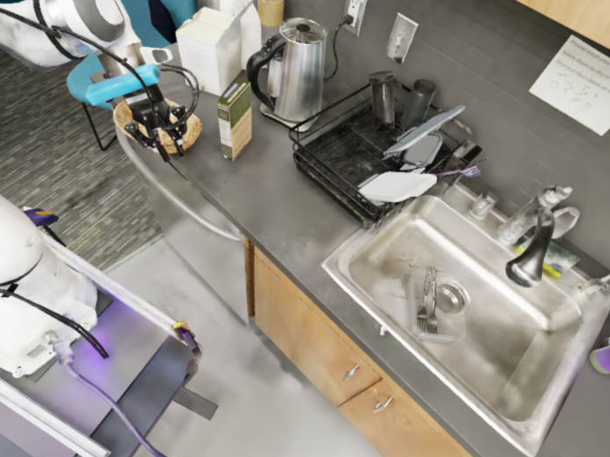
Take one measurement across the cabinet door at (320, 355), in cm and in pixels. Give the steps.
Physical size ≈ 45.5 cm
Edges: (254, 290), (358, 392)
Apparent size = sqrt((358 - 254)^2 + (392 - 290)^2) = 146 px
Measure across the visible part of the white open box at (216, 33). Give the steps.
Physical size ≈ 17.1 cm
Edges: (181, 25), (241, 40)
Apparent size = sqrt((241 - 181)^2 + (40 - 25)^2) = 62 px
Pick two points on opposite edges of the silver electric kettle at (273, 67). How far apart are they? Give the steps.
Physical size ≈ 20.2 cm
Edges: (246, 64), (323, 73)
Apparent size = sqrt((323 - 246)^2 + (73 - 64)^2) = 78 px
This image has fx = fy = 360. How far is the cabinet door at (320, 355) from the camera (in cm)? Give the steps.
Depth = focal length * physical size / apparent size = 360 * 45.5 / 146 = 112.2 cm
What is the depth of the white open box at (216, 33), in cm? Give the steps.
Depth = focal length * physical size / apparent size = 360 * 17.1 / 62 = 99.3 cm
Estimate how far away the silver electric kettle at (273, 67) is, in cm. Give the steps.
Depth = focal length * physical size / apparent size = 360 * 20.2 / 78 = 93.2 cm
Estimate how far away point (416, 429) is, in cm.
89.7
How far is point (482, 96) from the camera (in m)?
0.893
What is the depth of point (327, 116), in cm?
108.2
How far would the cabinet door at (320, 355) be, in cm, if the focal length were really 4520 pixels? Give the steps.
Depth = focal length * physical size / apparent size = 4520 * 45.5 / 146 = 1408.6 cm
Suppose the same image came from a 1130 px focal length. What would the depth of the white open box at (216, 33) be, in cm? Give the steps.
Depth = focal length * physical size / apparent size = 1130 * 17.1 / 62 = 311.7 cm
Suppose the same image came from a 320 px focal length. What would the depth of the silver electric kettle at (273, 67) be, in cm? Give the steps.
Depth = focal length * physical size / apparent size = 320 * 20.2 / 78 = 82.9 cm
